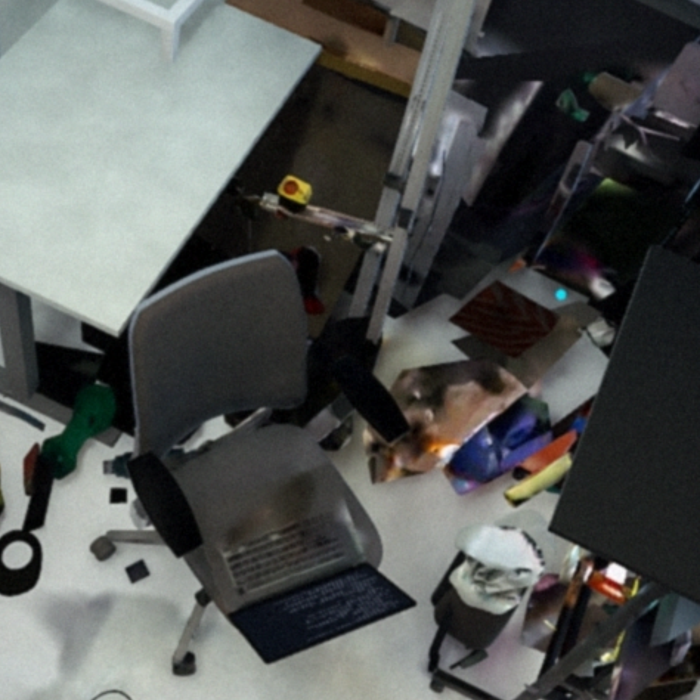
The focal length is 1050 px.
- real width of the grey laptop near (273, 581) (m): 0.35
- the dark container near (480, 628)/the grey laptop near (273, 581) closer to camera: grey laptop
